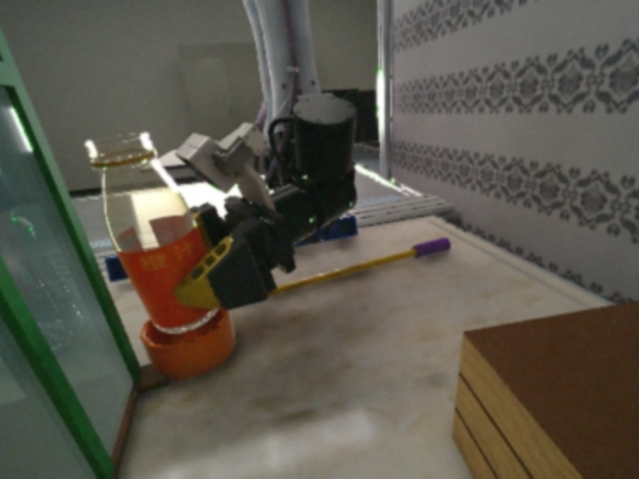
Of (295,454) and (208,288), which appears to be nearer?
(295,454)

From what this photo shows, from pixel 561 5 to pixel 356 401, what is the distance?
19.35 inches

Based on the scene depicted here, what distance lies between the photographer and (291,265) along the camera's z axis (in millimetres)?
292

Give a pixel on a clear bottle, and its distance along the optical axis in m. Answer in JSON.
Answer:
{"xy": [132, 180], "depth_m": 0.212}

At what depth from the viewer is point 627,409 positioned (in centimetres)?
11.4

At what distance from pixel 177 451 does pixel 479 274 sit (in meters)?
0.340

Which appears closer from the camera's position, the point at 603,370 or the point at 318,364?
the point at 603,370

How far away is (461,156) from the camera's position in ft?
1.892

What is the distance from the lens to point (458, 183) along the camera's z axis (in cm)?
59.9

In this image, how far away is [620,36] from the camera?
30.7 centimetres

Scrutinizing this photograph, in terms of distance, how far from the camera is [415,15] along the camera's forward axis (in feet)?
2.098

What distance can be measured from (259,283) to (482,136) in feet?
1.524

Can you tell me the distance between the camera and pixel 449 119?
591 mm

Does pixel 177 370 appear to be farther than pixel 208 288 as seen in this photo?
Yes

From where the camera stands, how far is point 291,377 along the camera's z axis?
25.4 cm

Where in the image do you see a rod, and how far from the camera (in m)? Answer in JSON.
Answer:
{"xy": [428, 246], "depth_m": 0.414}

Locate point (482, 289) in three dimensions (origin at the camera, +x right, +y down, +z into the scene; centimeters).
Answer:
(18.1, 5.6, 33.9)

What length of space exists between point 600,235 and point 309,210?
35.3 centimetres

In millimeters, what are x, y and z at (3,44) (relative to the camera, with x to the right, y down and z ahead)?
(-167, -104, 175)
